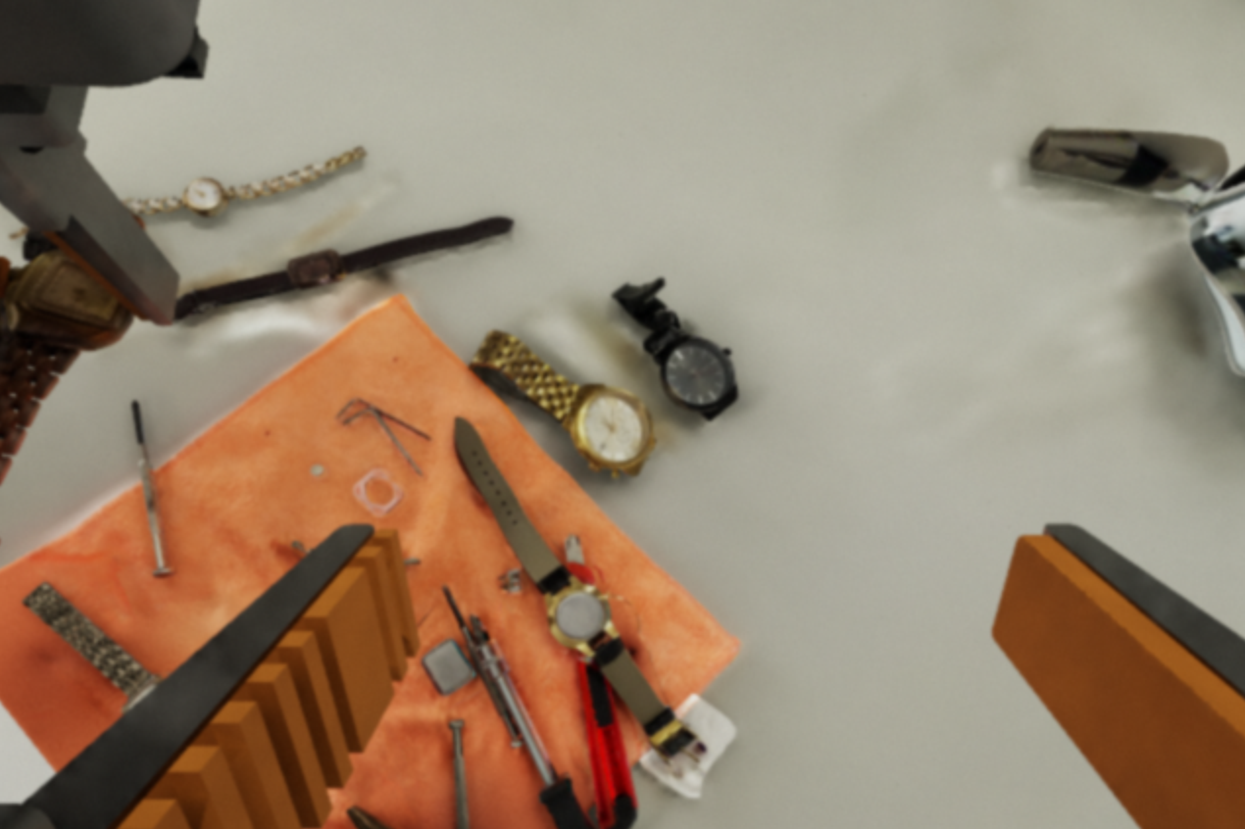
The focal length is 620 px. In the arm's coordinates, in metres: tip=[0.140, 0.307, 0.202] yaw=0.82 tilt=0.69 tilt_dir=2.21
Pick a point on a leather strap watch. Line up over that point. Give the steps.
Leather strap watch: at (589, 620)
Spot straight below the gripper: (599, 633)
Error right in the image ≈ -0.005 m
Error up in the image ≈ 0.007 m
Image right, in the arm's axes = (cos(yaw), sin(yaw)) = (cos(0.82), sin(0.82)) = (0.682, 0.731)
Image up, in the arm's axes = (-sin(yaw), cos(yaw)) = (-0.731, 0.682)
Move = error right * image right + error up * image up = -0.005 * (0.682, 0.731) + 0.007 * (-0.731, 0.682) = (-0.009, 0.001) m
Goal = tip + move = (0.140, 0.307) + (-0.009, 0.001) = (0.131, 0.308) m
Length of the move = sqrt((-0.009)^2 + 0.001^2) = 0.009 m
Lined up already (within 0.02 m)? 0.009 < 0.02, so yes
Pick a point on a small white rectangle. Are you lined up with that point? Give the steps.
Small white rectangle: at (712, 733)
Spot straight below the gripper: (599, 633)
Error right in the image ≈ 0.063 m
Error up in the image ≈ -0.052 m
Image right, in the arm's axes = (cos(yaw), sin(yaw)) = (cos(0.82), sin(0.82)) = (0.682, 0.731)
Image up, in the arm's axes = (-sin(yaw), cos(yaw)) = (-0.731, 0.682)
Move = error right * image right + error up * image up = 0.063 * (0.682, 0.731) + (-0.052) * (-0.731, 0.682) = (0.081, 0.011) m
Goal = tip + move = (0.140, 0.307) + (0.081, 0.011) = (0.221, 0.318) m
Length of the move = sqrt(0.081^2 + 0.011^2) = 0.082 m
Lined up (within 0.02 m)? 0.082 >= 0.02, so no
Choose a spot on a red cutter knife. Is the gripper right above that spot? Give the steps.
Red cutter knife: at (600, 720)
Spot straight below the gripper: (599, 633)
Error right in the image ≈ 0.002 m
Error up in the image ≈ -0.043 m
Image right, in the arm's axes = (cos(yaw), sin(yaw)) = (cos(0.82), sin(0.82)) = (0.682, 0.731)
Image up, in the arm's axes = (-sin(yaw), cos(yaw)) = (-0.731, 0.682)
Move = error right * image right + error up * image up = 0.002 * (0.682, 0.731) + (-0.043) * (-0.731, 0.682) = (0.033, -0.028) m
Goal = tip + move = (0.140, 0.307) + (0.033, -0.028) = (0.173, 0.279) m
Length of the move = sqrt(0.033^2 + (-0.028)^2) = 0.043 m
Lined up (within 0.02 m)? 0.043 >= 0.02, so no
